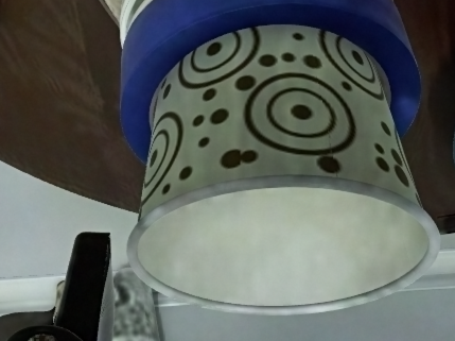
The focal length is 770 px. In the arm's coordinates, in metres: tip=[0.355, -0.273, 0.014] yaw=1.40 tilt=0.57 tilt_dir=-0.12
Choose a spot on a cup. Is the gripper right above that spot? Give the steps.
Cup: at (314, 134)
Spot straight below the gripper: (274, 5)
Error right in the picture ~ 0.006 m
Error up in the picture ~ -0.007 m
Picture right, in the arm's axes = (cos(yaw), sin(yaw)) = (cos(1.40), sin(1.40)) = (0.170, 0.985)
Picture up, in the arm's axes = (-sin(yaw), cos(yaw)) = (-0.985, 0.170)
Move = error right * picture right + error up * picture up = 0.006 * (0.170, 0.985) + (-0.007) * (-0.985, 0.170) = (0.008, 0.005) m
Goal = tip + move = (0.355, -0.273) + (0.008, 0.005) = (0.363, -0.268) m
Distance to move = sqrt(0.008**2 + 0.005**2) = 0.009 m
Lined up (within 0.02 m)? 0.009 < 0.02, so yes
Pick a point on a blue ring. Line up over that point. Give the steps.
Blue ring: at (195, 4)
Spot straight below the gripper: (274, 5)
Error right in the picture ~ -0.022 m
Error up in the picture ~ -0.007 m
Picture right, in the arm's axes = (cos(yaw), sin(yaw)) = (cos(1.40), sin(1.40)) = (0.170, 0.985)
Picture up, in the arm's axes = (-sin(yaw), cos(yaw)) = (-0.985, 0.170)
Move = error right * picture right + error up * picture up = -0.022 * (0.170, 0.985) + (-0.007) * (-0.985, 0.170) = (0.003, -0.023) m
Goal = tip + move = (0.355, -0.273) + (0.003, -0.023) = (0.358, -0.296) m
Distance to move = sqrt(0.003**2 + (-0.023)**2) = 0.023 m
Lined up to begin with (within 0.02 m)? 0.023 >= 0.02, so no
